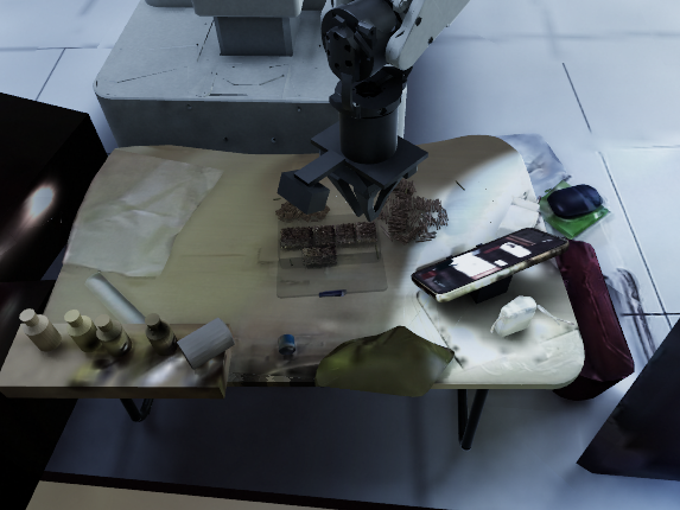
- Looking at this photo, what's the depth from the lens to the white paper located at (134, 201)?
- 752mm
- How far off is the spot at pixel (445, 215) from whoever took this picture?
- 715mm
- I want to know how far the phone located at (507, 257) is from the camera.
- 605mm
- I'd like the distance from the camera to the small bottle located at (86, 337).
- 560mm
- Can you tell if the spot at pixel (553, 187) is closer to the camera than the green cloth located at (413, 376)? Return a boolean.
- false
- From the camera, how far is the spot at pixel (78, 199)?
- 1039mm
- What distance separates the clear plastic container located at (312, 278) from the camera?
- 633mm
